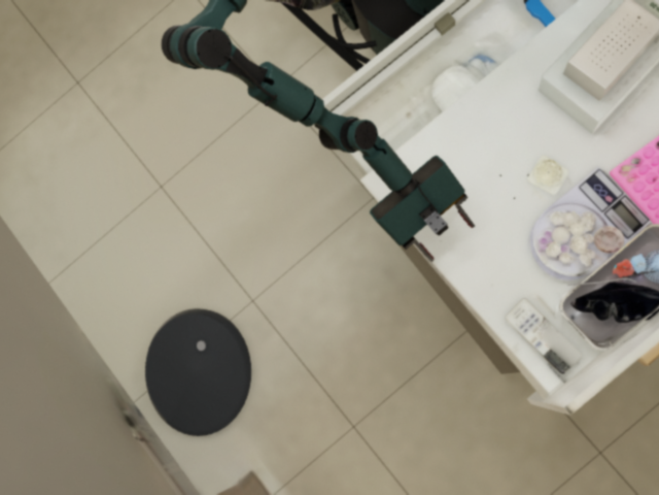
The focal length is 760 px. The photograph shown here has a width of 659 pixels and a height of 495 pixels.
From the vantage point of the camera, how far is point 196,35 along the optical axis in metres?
1.077

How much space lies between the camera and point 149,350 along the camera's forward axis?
89.81 inches

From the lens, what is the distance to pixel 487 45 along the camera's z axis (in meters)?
1.712

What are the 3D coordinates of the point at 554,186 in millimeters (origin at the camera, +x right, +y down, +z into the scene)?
(443, -121, 1503)

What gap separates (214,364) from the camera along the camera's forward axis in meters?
2.264

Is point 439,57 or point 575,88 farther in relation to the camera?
point 439,57

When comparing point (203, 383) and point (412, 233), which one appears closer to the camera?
point (412, 233)

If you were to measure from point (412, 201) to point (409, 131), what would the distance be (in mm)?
435

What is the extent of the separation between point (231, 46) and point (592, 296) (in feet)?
2.600

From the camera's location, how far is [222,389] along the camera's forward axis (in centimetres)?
226.1

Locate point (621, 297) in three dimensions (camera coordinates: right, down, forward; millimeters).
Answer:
(533, 91, 1396)

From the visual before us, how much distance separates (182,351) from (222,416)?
0.748 feet

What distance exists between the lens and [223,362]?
7.437ft

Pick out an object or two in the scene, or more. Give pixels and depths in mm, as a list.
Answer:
- light grey box (634, 52): 1388 mm
- round lavender plate (539, 232): 1467 mm
- white remote control (549, 349): 1439 mm
- digital scale (596, 191): 1479 mm
- cream flower ornaments (575, 227): 1443 mm

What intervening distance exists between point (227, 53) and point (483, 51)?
0.802 m

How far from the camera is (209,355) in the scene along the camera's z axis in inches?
89.24

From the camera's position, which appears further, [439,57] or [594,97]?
[439,57]

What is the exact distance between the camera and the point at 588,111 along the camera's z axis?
1.440 metres
